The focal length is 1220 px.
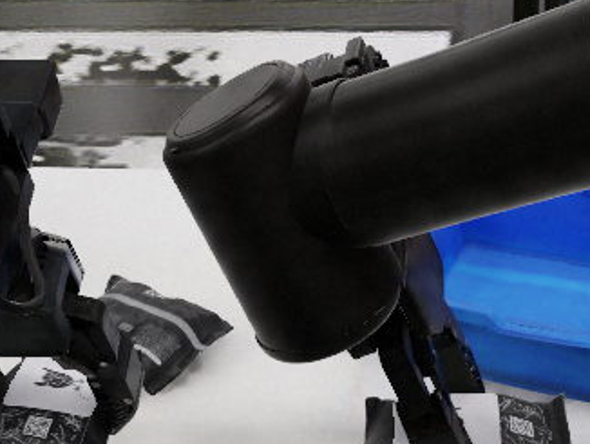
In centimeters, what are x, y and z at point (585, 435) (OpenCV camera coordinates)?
(20.4, 15.0, 84.6)

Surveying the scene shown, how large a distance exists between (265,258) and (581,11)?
168 mm

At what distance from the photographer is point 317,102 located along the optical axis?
0.52 meters

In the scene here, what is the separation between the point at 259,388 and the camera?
92.1 cm

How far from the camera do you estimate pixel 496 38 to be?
488mm

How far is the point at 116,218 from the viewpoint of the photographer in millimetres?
1173

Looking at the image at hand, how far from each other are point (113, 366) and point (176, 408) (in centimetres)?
20.6

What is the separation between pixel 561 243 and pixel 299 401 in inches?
11.43

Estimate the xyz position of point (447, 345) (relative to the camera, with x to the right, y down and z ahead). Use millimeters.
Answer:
(93, 75, 739)

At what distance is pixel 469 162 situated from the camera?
1.581 feet

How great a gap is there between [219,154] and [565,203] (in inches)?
23.19

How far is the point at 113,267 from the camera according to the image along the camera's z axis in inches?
43.06

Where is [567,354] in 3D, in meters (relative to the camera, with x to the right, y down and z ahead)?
(0.192, 0.093, 0.850)

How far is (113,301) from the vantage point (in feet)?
3.21

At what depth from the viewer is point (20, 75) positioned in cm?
70.4

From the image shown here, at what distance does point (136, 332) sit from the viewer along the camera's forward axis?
3.086 ft

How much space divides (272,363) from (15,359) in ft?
0.68
